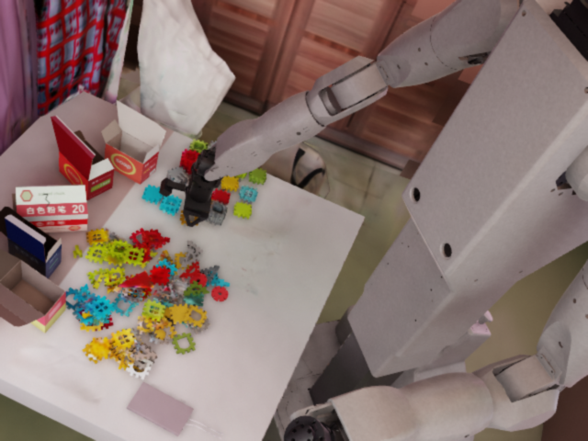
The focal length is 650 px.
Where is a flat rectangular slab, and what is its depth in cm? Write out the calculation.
Position in the image: (162, 415)
Edges: (135, 395), (186, 423)
Size in pixels = √((186 − 135)² + (423 − 395)²) = 58 px
True size ≈ 13.1 cm
Distance from the camera = focal length × true size / size in pixels = 650 × 13.1 / 58 = 146.8 cm
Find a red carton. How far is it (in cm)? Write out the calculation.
Position in the image: (73, 166)
Edges: (55, 135), (108, 190)
Size in pixels = √((108 − 55)² + (190 − 135)²) = 76 px
True size ≈ 19.7 cm
Distance from the camera = focal length × true size / size in pixels = 650 × 19.7 / 76 = 168.5 cm
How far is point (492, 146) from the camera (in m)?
0.952
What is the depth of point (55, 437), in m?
1.803
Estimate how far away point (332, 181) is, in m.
2.711
